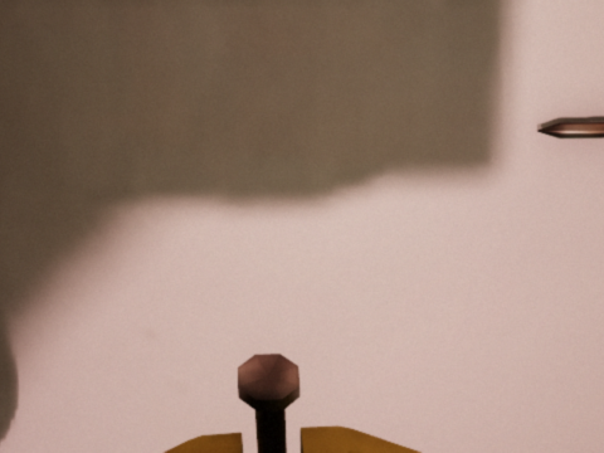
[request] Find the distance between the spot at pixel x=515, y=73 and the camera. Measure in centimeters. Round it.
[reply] 16
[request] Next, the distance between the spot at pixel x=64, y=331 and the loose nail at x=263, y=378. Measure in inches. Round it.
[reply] 4
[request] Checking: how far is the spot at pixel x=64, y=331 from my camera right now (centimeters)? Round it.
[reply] 18
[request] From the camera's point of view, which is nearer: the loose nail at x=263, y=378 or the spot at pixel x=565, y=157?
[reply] loose nail at x=263, y=378
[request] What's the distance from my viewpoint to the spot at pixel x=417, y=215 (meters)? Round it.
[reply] 0.18
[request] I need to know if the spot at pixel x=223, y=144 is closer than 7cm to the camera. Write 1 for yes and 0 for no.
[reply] 0
